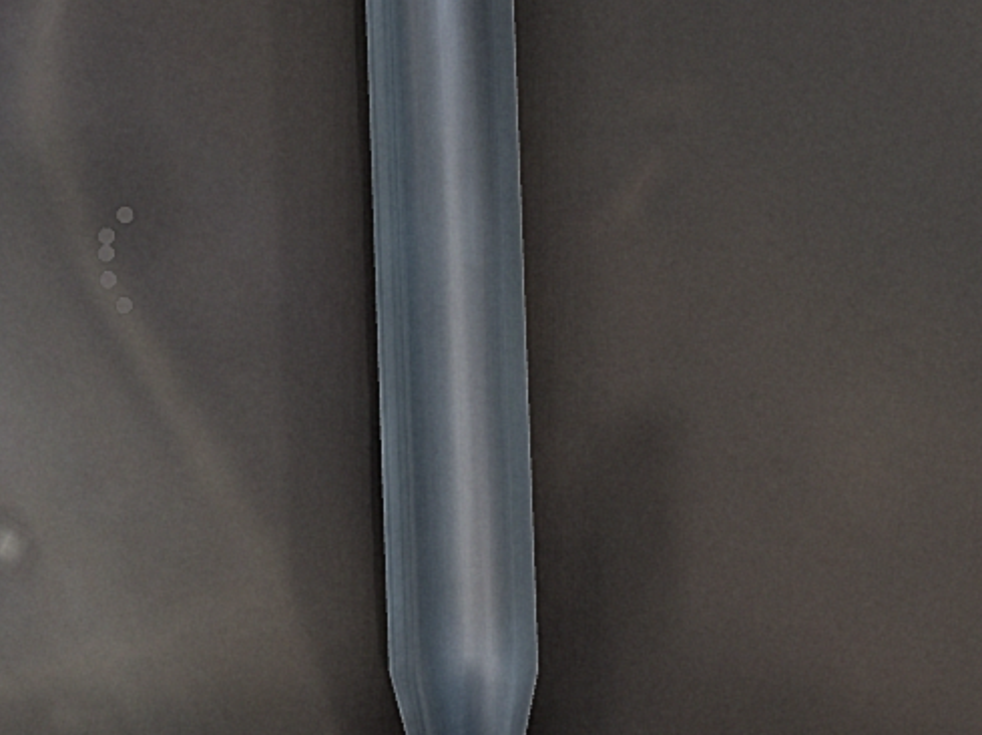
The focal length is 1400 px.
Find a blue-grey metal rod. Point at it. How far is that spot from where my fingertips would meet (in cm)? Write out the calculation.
Where the fingertips would meet: at (345, 581), depth ≈ 7.3 cm
Blue-grey metal rod: at (454, 298), depth ≈ 13.4 cm
Ahead = object depth - fingertip depth = 13.4 - 7.3 = 6.1 cm
Right of the fingertips ≈ 1.1 cm
Down from the fingertips ≈ -1.7 cm
Straight-line distance = √(ahead² + right² + down²) = √(6.1² + 1.1² + (-1.7)²) = 6.4 cm
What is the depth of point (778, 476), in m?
0.14
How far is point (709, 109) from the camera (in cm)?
14.5
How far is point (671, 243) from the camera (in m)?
0.14
